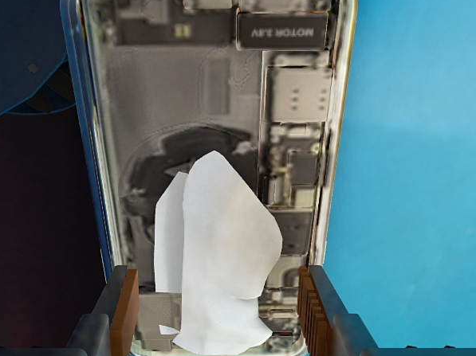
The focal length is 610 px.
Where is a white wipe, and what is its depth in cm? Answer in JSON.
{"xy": [193, 247], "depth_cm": 18.6}
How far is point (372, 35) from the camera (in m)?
0.161
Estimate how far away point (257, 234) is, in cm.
18.5
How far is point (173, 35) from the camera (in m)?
0.160
